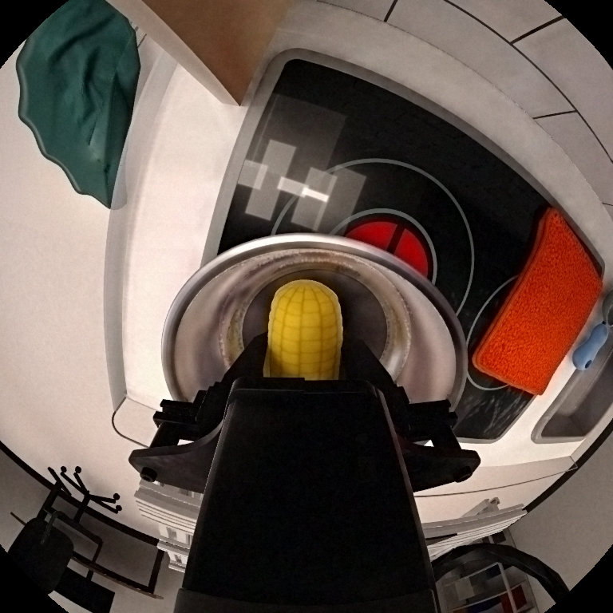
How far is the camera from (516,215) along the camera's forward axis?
0.108m

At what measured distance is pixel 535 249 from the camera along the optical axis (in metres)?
0.111

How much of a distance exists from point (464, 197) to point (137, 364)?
0.213 m

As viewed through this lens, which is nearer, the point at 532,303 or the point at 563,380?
the point at 532,303

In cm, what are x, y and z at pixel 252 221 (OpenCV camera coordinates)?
(-2.4, -3.8, 11.3)

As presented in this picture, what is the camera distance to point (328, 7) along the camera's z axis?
70 mm

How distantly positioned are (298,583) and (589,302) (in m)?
0.242

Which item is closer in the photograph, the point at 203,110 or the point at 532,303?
the point at 203,110

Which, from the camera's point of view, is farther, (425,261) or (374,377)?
(425,261)

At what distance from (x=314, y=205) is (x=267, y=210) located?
0.021 m

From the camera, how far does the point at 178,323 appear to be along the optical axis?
8.2 centimetres

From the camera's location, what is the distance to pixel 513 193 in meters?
0.103

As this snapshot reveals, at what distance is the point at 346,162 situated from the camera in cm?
10.2

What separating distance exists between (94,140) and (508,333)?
801 mm

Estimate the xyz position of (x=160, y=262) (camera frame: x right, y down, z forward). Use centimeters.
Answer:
(-7.6, -2.3, 12.3)

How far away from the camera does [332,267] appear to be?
0.394ft

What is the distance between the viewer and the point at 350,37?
0.079 m
